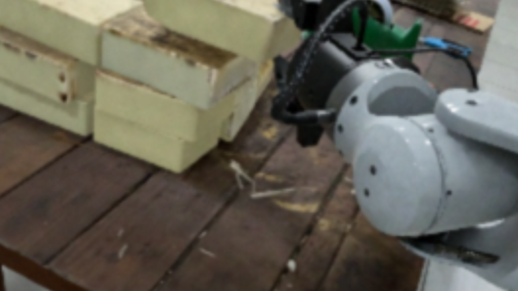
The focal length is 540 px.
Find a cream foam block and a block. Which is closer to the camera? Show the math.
Cream foam block: at (220, 18), depth ≈ 51.0 cm
Block: at (132, 107), depth ≈ 59.7 cm
Comparison: 51.0 < 59.7
Closer to the camera: cream foam block
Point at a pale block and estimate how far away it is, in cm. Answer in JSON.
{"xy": [51, 2], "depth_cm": 58.4}
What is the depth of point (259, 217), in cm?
60.2
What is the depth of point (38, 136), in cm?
63.7
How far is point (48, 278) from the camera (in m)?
0.497
